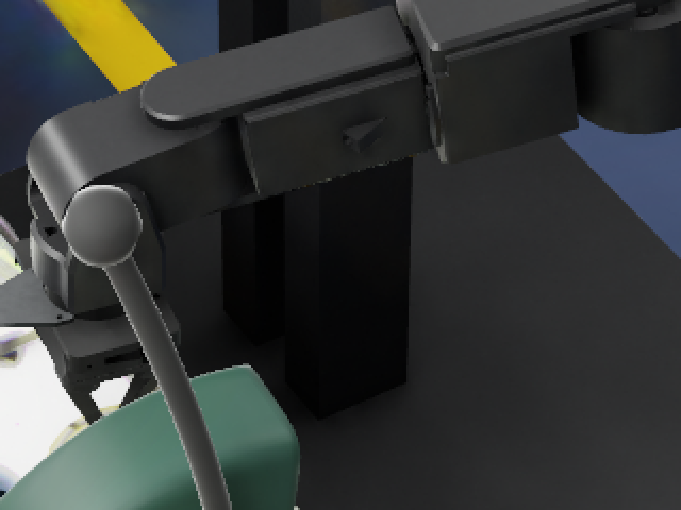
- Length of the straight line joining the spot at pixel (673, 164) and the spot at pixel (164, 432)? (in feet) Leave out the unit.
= 5.9
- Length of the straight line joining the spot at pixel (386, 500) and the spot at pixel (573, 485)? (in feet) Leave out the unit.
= 0.5
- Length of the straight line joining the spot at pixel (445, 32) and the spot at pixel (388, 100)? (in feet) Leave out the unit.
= 0.2
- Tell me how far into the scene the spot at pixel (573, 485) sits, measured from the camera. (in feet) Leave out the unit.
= 10.4
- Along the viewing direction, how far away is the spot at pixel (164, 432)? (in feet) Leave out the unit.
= 6.8
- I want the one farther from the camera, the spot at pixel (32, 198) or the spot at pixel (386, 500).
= spot at pixel (386, 500)
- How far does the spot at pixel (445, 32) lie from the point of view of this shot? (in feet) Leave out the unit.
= 7.4
